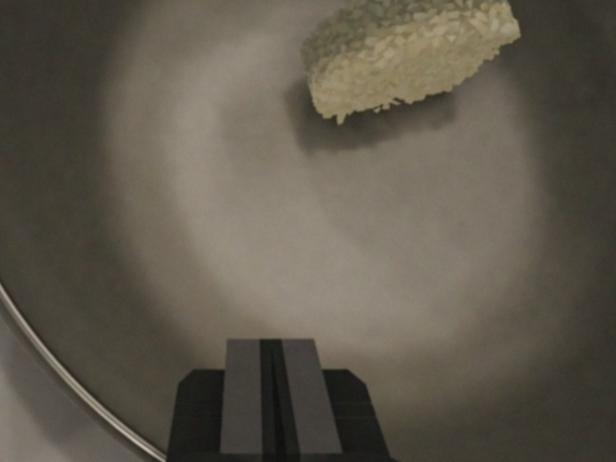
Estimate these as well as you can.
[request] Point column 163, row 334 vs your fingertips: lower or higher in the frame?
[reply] Higher.
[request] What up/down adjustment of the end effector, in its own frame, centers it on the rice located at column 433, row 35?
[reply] Up: 4.5 centimetres.
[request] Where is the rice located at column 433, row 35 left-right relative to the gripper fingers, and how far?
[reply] Right: 4.3 centimetres.
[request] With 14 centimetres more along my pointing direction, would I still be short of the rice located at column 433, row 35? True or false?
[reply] False.
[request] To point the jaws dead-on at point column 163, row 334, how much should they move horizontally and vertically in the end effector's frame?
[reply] Left: 2.4 centimetres; down: 3.1 centimetres.
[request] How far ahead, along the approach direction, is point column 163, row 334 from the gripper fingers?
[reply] 10.1 centimetres.
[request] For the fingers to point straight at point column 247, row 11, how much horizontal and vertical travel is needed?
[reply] Left: 0.1 centimetres; up: 4.6 centimetres.
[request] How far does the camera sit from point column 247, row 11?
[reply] 28.0 centimetres.
